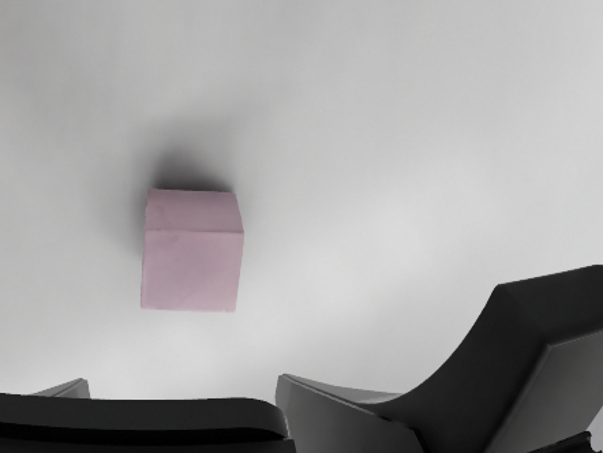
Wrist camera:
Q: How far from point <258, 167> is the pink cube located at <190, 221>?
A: 4.0 centimetres
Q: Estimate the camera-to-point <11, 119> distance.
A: 17.1 centimetres
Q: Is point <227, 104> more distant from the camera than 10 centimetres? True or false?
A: True
